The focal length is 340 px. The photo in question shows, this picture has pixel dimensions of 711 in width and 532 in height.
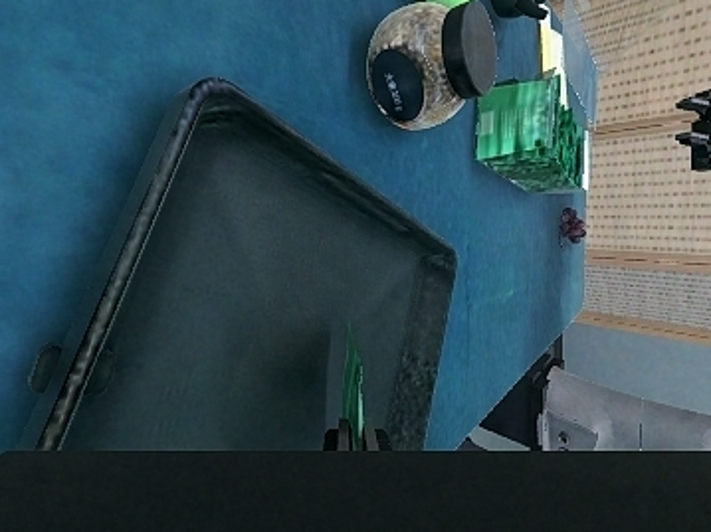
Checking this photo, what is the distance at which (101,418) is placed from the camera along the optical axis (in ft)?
0.519

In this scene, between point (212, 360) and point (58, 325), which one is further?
point (212, 360)

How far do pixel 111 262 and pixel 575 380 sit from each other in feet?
2.639

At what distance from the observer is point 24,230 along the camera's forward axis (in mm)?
130

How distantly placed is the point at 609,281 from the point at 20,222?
1806mm

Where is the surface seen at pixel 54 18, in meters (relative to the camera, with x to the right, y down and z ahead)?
(-0.124, -0.102, 0.125)

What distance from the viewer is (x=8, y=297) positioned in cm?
13.0

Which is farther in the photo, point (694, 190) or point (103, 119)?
point (694, 190)

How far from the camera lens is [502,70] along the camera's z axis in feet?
1.574

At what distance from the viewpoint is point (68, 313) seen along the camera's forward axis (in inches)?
5.70

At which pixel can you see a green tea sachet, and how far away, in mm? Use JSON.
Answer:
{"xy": [506, 117], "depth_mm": 400}

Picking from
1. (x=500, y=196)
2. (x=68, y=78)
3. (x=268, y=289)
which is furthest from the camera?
(x=500, y=196)

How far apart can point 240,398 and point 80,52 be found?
193 mm

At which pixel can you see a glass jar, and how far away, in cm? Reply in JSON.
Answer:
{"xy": [401, 76], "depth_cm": 24.6}

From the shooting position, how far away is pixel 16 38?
118 mm

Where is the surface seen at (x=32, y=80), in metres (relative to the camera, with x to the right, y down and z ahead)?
(-0.129, -0.075, 0.124)

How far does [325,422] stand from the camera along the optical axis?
27.0 cm

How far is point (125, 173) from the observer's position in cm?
15.2

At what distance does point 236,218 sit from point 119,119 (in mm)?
73
